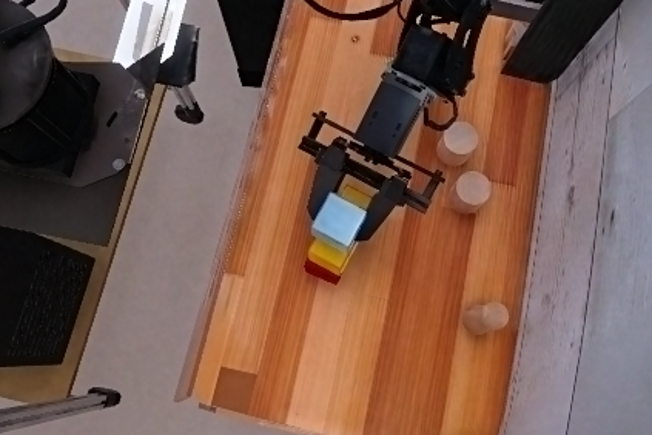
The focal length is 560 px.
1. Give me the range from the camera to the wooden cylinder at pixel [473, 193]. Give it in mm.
453 mm.
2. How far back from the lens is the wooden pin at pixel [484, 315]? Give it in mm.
405 mm from the camera.
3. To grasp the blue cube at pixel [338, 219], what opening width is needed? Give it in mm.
I'd say 30 mm.
